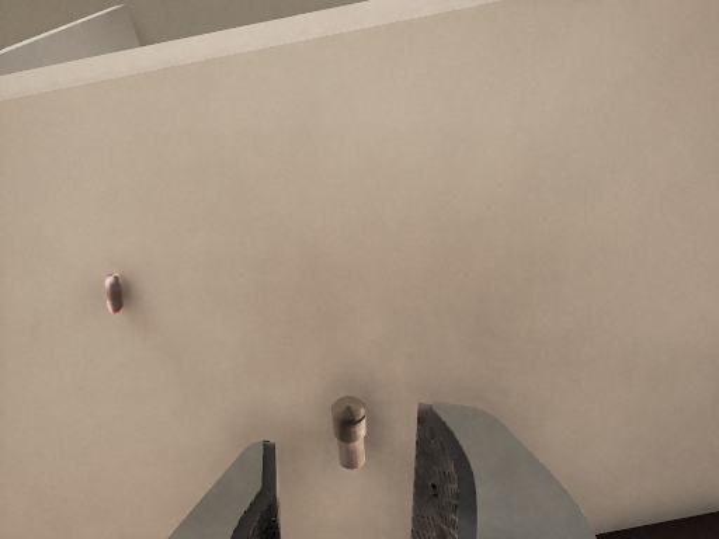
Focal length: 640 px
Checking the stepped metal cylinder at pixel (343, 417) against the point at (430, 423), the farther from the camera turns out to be the stepped metal cylinder at pixel (343, 417).
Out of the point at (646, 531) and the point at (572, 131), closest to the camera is the point at (572, 131).
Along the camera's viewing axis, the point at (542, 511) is 8.6cm out.
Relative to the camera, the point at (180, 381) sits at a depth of 13.7cm.
